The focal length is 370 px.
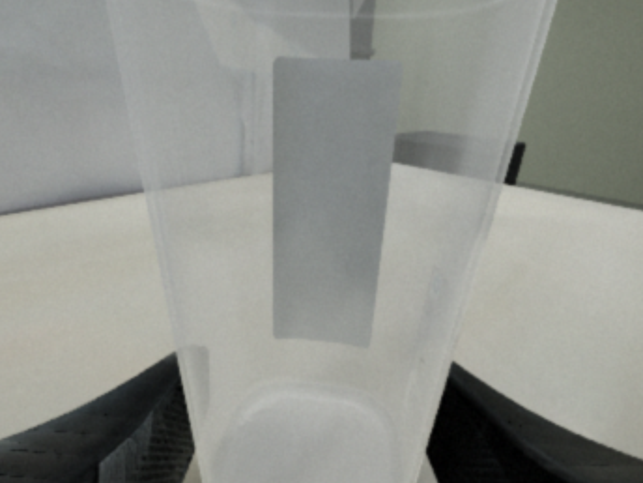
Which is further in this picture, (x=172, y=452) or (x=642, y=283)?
(x=642, y=283)

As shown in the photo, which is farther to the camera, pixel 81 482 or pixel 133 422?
pixel 133 422

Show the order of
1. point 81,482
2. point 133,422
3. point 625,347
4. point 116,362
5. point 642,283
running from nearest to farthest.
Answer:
point 81,482 < point 133,422 < point 116,362 < point 625,347 < point 642,283

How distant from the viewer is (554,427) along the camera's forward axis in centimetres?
7.2

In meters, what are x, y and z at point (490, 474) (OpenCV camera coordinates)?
(0.034, 0.047, 0.073)

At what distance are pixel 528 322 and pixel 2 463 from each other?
230 millimetres

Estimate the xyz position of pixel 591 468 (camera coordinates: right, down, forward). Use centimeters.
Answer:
(4.1, 3.5, 5.6)

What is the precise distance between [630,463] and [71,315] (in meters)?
0.230

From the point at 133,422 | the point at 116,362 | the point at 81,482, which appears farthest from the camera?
the point at 116,362

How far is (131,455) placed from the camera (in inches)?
2.46

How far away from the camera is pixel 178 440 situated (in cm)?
8.9

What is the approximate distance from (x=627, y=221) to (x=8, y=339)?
1.740 ft

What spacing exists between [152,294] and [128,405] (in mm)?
159

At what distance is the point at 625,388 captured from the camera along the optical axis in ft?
0.548

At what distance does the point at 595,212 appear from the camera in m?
0.427

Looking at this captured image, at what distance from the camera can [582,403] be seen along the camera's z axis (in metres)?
0.157

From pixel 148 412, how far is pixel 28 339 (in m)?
0.151

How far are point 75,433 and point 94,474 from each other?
15 mm

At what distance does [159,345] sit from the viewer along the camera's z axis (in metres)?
0.177

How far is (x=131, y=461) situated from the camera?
0.205 feet

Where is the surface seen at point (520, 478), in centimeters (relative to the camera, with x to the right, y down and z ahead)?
(3.4, 4.1, 6.2)

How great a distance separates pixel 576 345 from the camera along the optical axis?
0.195 m

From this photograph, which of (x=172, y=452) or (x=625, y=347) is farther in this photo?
(x=625, y=347)
